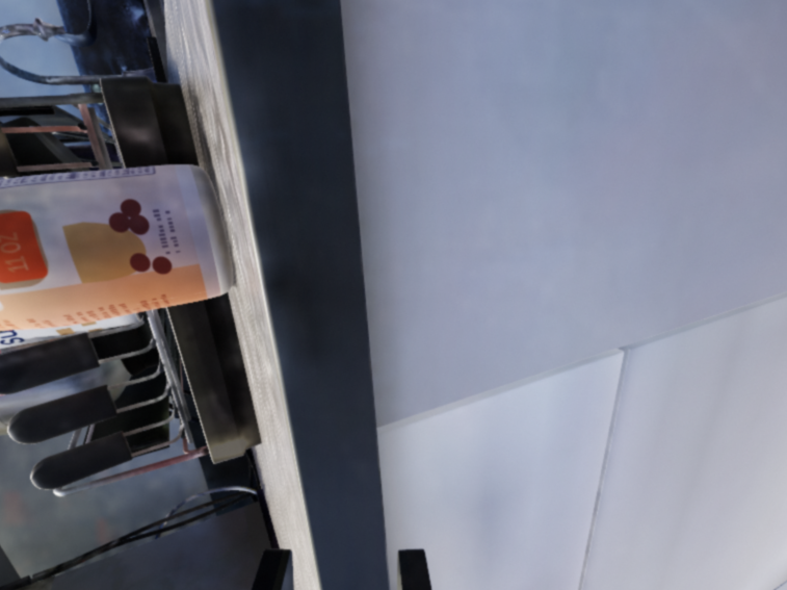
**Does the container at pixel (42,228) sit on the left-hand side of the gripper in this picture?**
Yes

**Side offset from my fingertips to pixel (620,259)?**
Right 14.2 cm

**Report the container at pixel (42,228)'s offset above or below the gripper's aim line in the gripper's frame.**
Up 8.7 cm

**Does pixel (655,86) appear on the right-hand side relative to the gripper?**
Yes

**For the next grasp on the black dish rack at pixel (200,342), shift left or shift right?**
Left

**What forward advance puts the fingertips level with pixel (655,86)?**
Around 12.4 cm

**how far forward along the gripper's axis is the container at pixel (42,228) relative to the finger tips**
Around 9.1 cm

